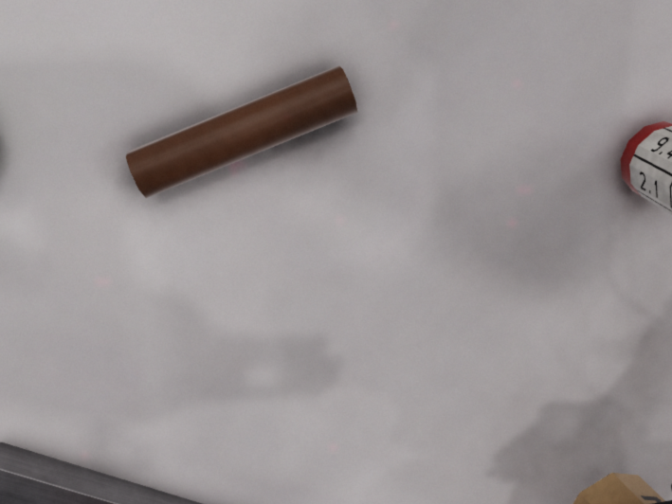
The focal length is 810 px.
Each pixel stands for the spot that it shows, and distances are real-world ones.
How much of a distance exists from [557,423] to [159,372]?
18.7 centimetres

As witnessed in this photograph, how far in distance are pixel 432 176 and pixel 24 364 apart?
0.599ft

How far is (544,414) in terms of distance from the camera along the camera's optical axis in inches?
14.98

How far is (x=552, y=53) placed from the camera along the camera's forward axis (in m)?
0.316

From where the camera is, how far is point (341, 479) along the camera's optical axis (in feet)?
1.232

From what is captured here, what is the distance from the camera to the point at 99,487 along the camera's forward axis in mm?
341

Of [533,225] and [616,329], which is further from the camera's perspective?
[616,329]

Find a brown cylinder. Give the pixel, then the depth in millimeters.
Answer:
[241, 138], 290 millimeters

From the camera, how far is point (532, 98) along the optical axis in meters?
0.321

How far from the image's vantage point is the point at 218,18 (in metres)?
0.290

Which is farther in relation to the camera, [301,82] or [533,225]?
[533,225]

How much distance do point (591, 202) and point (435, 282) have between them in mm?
73

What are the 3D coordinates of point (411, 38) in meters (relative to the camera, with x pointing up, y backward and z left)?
(0.079, -0.304, -0.028)

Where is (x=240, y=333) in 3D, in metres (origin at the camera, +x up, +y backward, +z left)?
(-0.034, -0.338, 0.040)

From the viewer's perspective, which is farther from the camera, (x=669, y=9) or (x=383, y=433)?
(x=383, y=433)

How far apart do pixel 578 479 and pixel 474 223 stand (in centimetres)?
15.1

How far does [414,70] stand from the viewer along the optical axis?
0.309 meters

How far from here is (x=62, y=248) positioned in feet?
1.022
